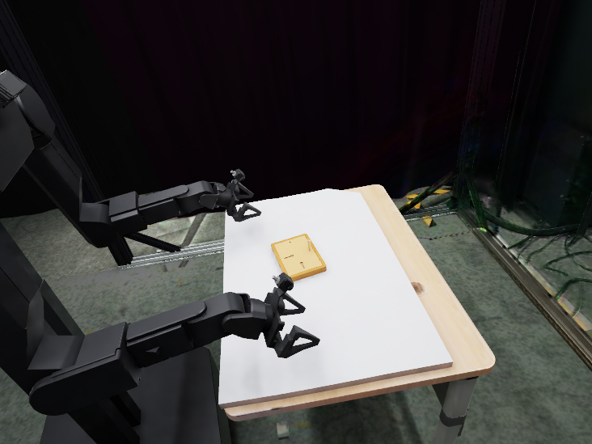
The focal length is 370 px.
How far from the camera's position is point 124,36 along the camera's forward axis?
199.8cm

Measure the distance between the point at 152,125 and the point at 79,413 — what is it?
1.718m

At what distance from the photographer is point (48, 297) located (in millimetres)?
918

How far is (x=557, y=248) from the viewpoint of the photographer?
6.666 feet

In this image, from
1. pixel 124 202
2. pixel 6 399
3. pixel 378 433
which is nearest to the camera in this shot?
pixel 124 202

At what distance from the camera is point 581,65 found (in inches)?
69.24

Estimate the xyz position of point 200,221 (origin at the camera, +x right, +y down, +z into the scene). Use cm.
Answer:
(-69.5, -0.6, 268.3)

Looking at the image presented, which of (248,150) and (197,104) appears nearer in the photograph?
(197,104)

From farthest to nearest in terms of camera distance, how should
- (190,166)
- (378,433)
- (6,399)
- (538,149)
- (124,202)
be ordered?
(190,166), (538,149), (6,399), (378,433), (124,202)

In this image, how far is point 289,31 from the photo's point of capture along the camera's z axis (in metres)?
2.022

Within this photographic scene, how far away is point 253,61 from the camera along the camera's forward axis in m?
2.106

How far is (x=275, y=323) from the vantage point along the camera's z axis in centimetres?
71.5

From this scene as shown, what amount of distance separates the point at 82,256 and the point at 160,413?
161.5 centimetres

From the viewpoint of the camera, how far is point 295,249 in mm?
1124

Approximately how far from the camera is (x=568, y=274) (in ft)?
6.162

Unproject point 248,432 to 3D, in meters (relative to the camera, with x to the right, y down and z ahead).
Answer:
(-0.184, 0.817, 1.438)

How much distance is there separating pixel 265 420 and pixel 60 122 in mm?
1668

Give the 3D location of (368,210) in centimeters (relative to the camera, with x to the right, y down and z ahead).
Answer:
(24.9, -3.9, 127.7)

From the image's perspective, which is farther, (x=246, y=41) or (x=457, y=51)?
(x=457, y=51)

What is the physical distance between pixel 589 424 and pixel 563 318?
45.2 cm

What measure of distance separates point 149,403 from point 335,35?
1983mm

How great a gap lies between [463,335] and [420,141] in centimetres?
185.9

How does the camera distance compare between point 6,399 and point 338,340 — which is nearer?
point 338,340
